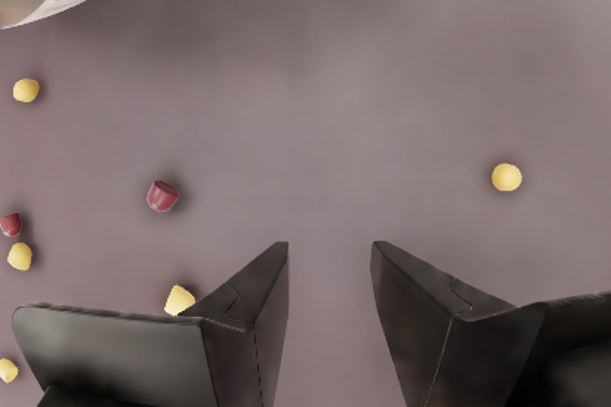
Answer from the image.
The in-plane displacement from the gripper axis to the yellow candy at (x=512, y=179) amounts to 89 mm to the right and 11 mm up.
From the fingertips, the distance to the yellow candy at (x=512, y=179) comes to 100 mm.
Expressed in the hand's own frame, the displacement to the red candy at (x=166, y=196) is 66 mm to the left, 5 mm up and 44 mm forward.
